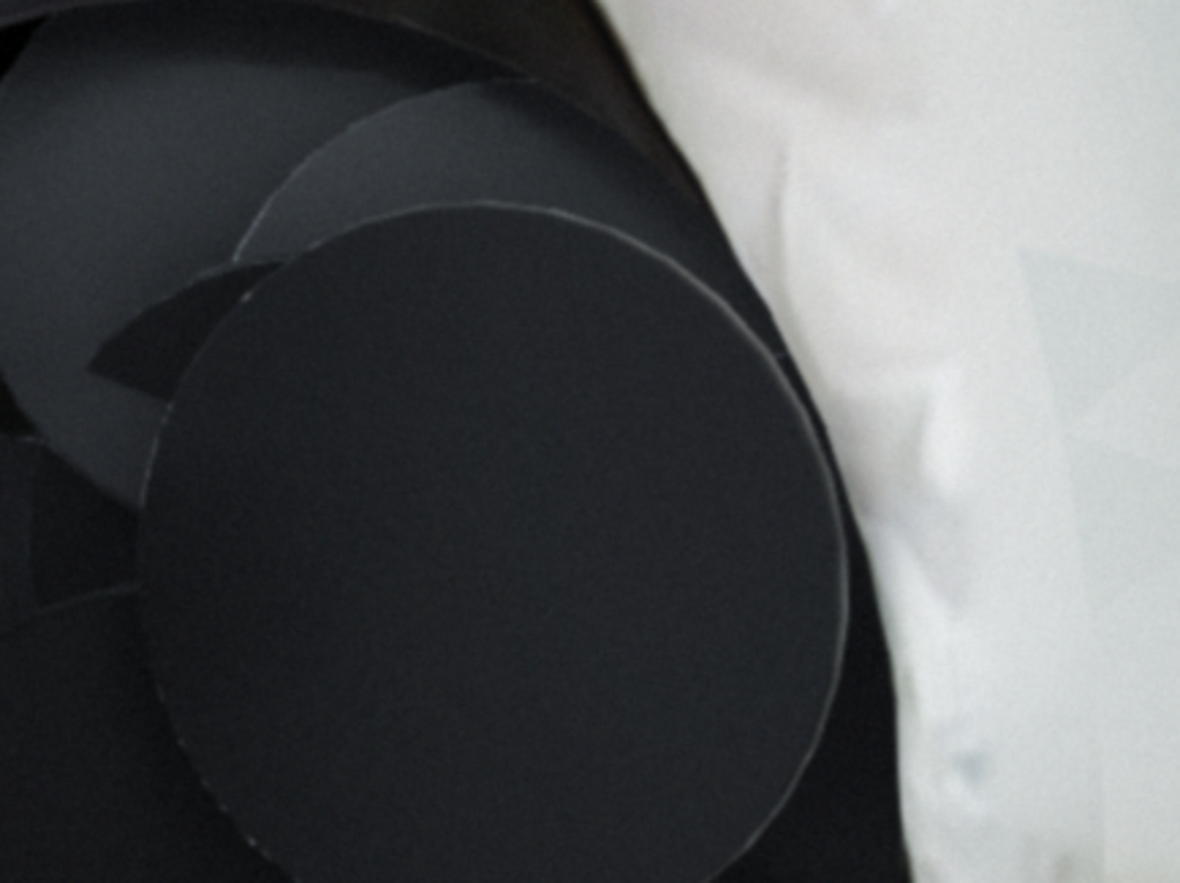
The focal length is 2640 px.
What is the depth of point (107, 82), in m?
0.308
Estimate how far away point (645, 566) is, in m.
0.258
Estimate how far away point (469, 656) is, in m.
0.266
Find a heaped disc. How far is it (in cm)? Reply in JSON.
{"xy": [509, 561], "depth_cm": 26.3}
